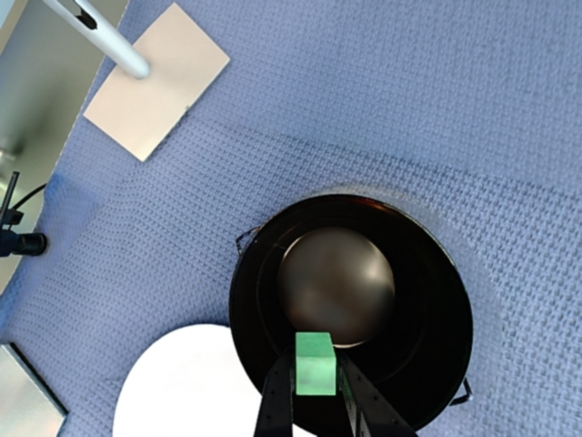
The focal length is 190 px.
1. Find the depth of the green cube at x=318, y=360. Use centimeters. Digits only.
9.8
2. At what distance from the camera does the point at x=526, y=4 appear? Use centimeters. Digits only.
22.3
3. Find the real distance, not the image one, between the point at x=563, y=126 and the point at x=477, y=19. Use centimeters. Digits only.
15.5
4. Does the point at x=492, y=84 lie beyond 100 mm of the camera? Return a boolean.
true
